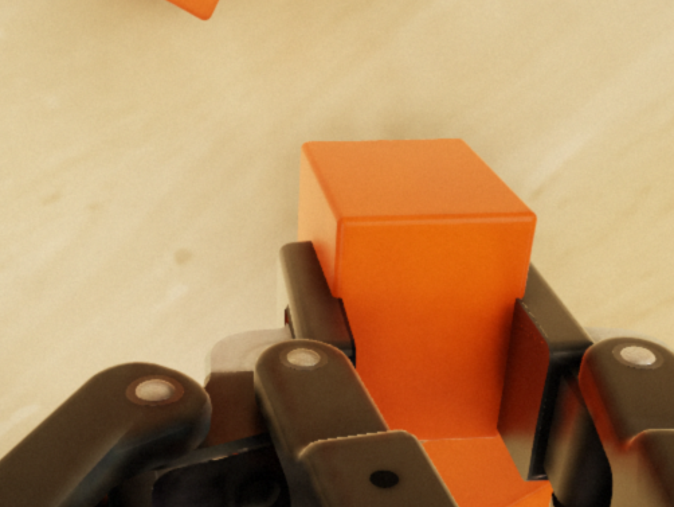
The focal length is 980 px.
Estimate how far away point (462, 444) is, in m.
0.21
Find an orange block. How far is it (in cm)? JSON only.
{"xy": [459, 249], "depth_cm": 13.3}
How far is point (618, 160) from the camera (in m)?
0.19
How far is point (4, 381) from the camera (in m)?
0.21
